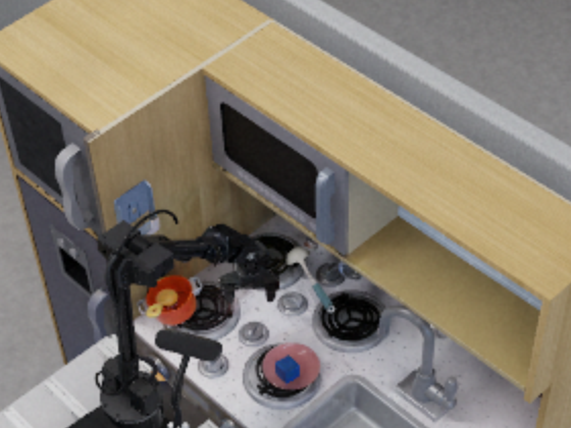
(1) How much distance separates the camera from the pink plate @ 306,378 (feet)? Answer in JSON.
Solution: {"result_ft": 7.1}
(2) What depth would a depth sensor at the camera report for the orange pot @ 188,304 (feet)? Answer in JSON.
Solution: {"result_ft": 7.4}
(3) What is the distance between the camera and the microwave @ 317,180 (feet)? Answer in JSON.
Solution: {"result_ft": 6.4}
